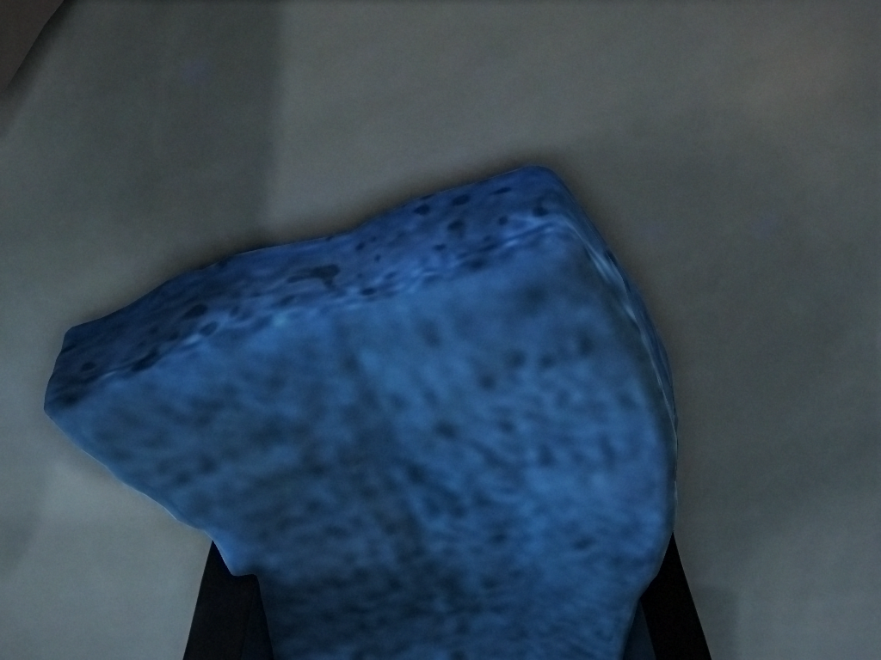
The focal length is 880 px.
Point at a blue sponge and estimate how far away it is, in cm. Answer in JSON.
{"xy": [425, 510], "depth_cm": 10.8}
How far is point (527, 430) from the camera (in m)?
0.098
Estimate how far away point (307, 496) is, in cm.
10.5
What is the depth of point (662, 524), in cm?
10.2
